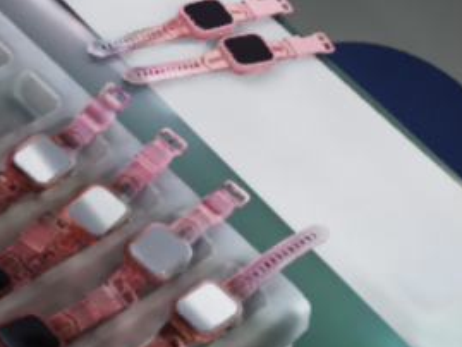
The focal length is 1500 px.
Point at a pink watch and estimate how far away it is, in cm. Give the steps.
Position in the image: (107, 217)
Edges: (80, 191), (111, 233)
Span in the image = √((111 − 80)² + (233 − 191)²) = 52 px
Physical span ≈ 4.4 cm
Depth = focal length × physical span / span in the image = 1500 × 4.4 / 52 = 126.9 cm
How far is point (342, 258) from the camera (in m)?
1.325
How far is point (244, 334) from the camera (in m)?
1.161
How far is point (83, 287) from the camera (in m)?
1.173
